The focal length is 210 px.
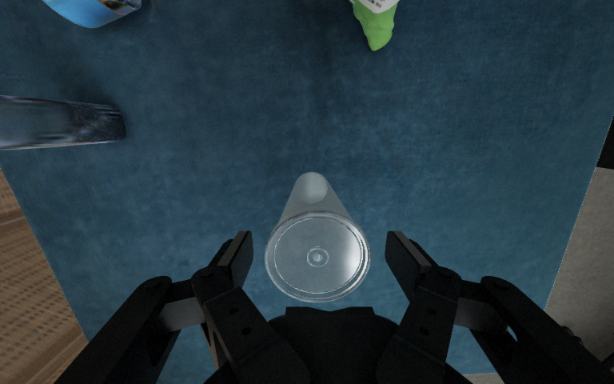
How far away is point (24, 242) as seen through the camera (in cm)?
70.5

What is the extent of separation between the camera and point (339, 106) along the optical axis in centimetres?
22.8

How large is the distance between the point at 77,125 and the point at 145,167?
0.234ft

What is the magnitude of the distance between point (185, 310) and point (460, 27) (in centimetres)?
31.3

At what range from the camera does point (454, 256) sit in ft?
0.94

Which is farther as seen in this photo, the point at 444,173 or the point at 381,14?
the point at 444,173

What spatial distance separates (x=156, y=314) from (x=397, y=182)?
24.8 centimetres

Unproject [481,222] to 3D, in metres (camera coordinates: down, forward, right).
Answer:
(0.038, 0.270, 0.223)

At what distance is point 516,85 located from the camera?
22.3 cm

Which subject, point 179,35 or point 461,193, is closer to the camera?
point 179,35

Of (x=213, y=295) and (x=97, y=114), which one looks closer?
(x=213, y=295)

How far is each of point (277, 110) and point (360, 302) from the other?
0.28 m

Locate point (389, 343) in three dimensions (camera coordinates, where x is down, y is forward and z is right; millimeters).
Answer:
(38, 54, 21)

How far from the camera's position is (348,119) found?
9.16 inches

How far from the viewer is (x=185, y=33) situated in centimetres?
20.8

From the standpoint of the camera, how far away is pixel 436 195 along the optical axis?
25.9 centimetres

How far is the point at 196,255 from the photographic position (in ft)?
0.93
